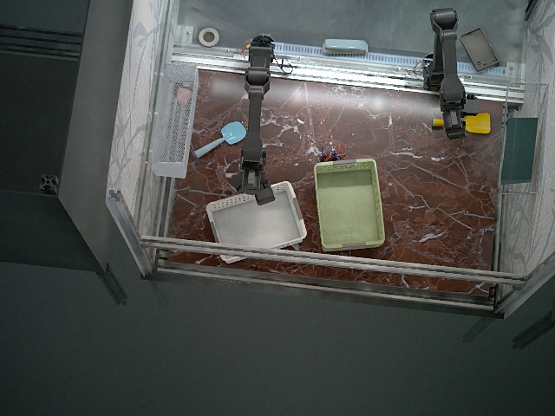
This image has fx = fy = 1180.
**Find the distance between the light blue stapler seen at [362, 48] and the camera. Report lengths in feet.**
About 13.6 feet.

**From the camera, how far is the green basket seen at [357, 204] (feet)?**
About 13.2 feet.

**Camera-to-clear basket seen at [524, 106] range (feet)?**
About 12.5 feet.

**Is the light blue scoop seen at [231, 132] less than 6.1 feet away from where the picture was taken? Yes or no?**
No.

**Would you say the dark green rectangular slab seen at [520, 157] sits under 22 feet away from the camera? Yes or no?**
Yes.

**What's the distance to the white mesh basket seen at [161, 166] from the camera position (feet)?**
About 12.3 feet.

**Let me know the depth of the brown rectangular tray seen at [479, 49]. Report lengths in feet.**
About 13.8 feet.

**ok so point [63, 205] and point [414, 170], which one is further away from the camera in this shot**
Point [414, 170].

